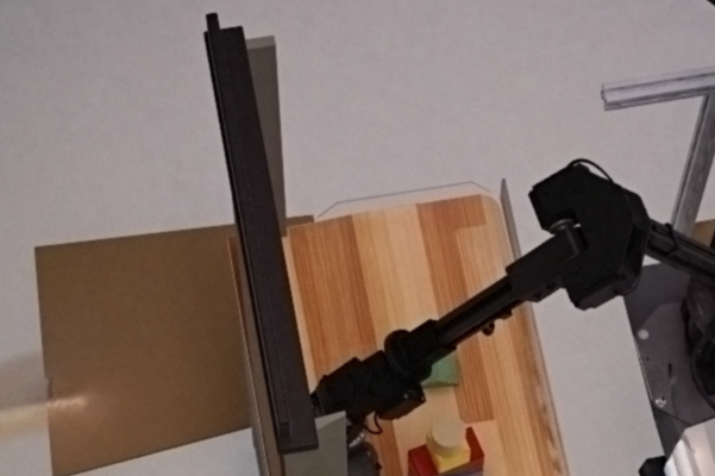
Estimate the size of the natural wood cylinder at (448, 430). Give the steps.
Actual size ≈ 3.8 cm
Endpoints: (448, 414), (448, 458)
Size in pixels = 458 - 414 = 44 px
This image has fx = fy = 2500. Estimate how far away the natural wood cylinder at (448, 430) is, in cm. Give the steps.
Distance from the camera = focal length × actual size / size in pixels = 2500 × 3.8 / 44 = 215.9 cm
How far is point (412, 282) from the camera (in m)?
2.269
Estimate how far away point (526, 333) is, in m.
2.251
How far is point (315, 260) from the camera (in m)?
2.278
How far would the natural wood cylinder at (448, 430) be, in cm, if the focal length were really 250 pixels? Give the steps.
Distance from the camera = focal length × actual size / size in pixels = 250 × 3.8 / 44 = 21.6 cm
